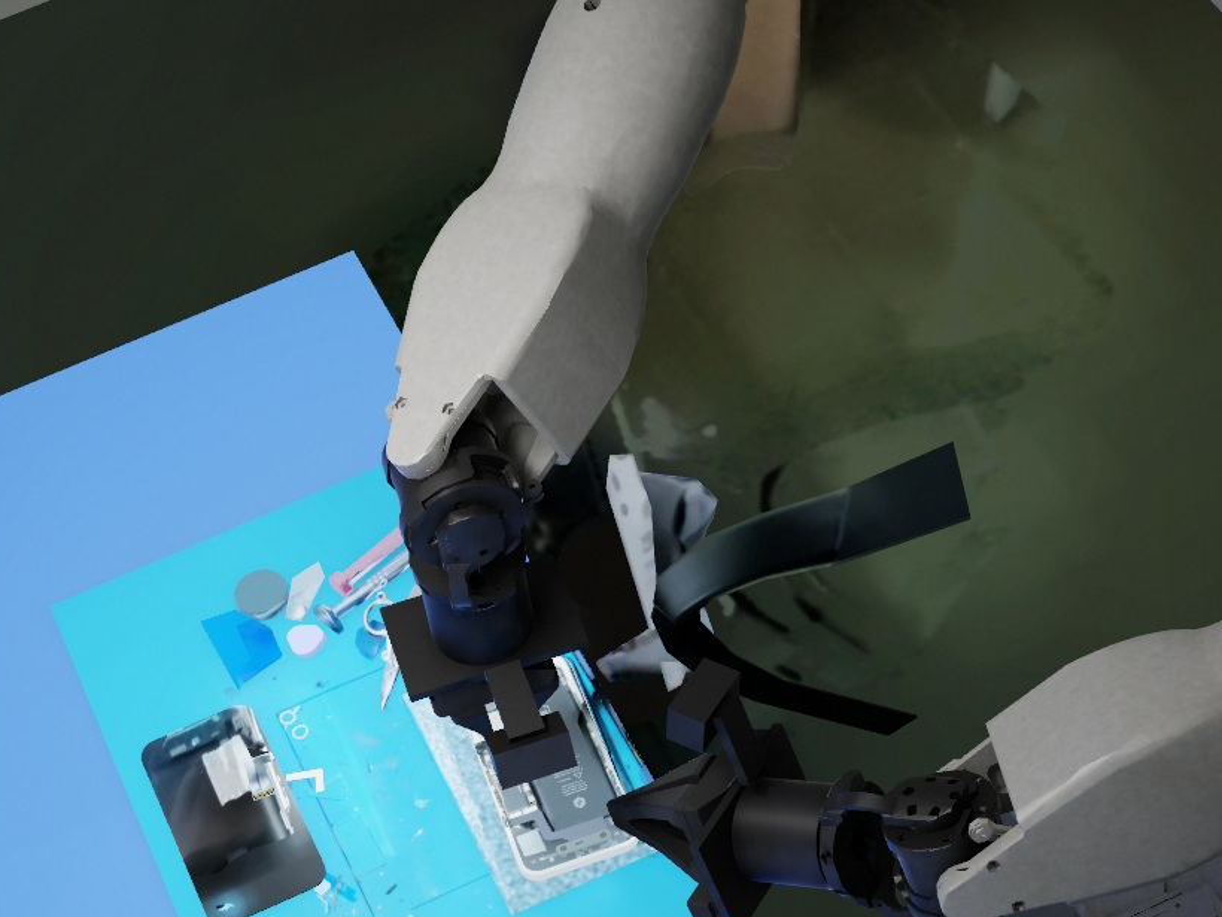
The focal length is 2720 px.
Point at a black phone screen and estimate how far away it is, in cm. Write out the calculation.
Location: (231, 829)
Edges: (174, 840), (290, 789)
Apparent size = sqrt((290 - 174)**2 + (840 - 789)**2) = 127 px
True size ~ 7.5 cm
Distance from the camera = focal length * true size / apparent size = 2720 * 7.5 / 127 = 160.6 cm
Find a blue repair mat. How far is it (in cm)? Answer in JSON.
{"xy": [158, 656], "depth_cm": 170.6}
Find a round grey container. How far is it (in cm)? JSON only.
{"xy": [267, 585], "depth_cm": 171.4}
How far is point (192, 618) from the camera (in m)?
1.721
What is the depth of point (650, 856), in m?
1.560
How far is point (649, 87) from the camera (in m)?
1.431
